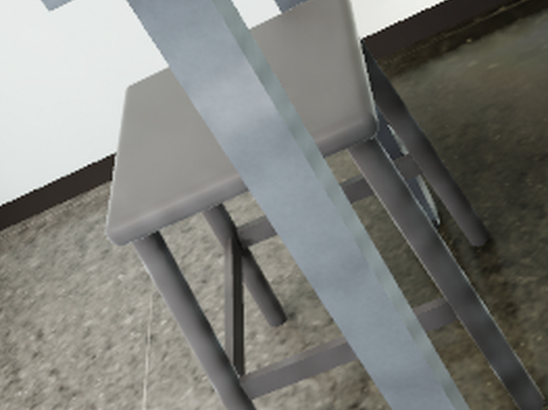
- Work out whether the point at [380, 284] or the point at [449, 177] is the more distant one.
= point at [449, 177]
- I'd like the distance from the camera to the stool seen at [186, 177]. (in feet) Digits only.
= 3.6
- How far away from the viewer does the point at [374, 63] sit in feet? Digits only.
= 4.2
- Say the depth of the point at [201, 146]. (in feet) Digits only.
= 3.7
- Give me the direct distance from the point at [253, 279] to the stool seen at [186, 177]. (in feet) Digits only.
= 1.4
- Checking: how far is the point at [253, 279] from my camera right now in feet? Digits only.
= 4.9
- Please verify whether the lens is less than 11 ft from the point at [442, 182]. Return a boolean.
= True
